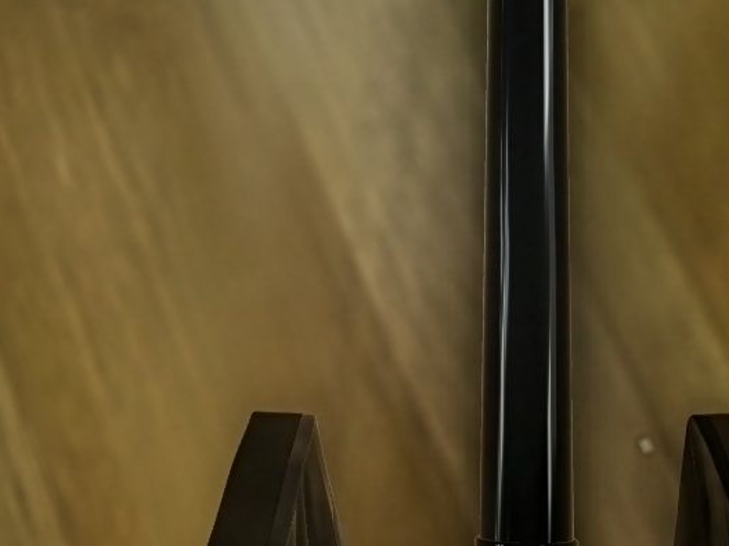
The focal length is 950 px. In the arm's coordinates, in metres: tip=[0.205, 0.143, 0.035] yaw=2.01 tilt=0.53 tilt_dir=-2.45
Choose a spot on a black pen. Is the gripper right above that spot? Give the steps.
Black pen: at (523, 10)
Spot straight below the gripper: (517, 488)
Offset right in the image ≈ 0.001 m
Offset up in the image ≈ 0.060 m
Image right, in the arm's axes = (cos(yaw), sin(yaw)) = (cos(2.01), sin(2.01)) = (-0.425, 0.905)
Image up, in the arm's axes = (-sin(yaw), cos(yaw)) = (-0.905, -0.425)
Move = offset right · image right + offset up · image up = 0.001 · (-0.425, 0.905) + 0.060 · (-0.905, -0.425) = (-0.055, -0.025) m
Target = tip + move = (0.205, 0.143) + (-0.055, -0.025) = (0.150, 0.118) m
Distance to move = √((-0.055)² + (-0.025)²) = 0.060 m
Lined up (within 0.02 m)? 0.060 ≥ 0.02, so no
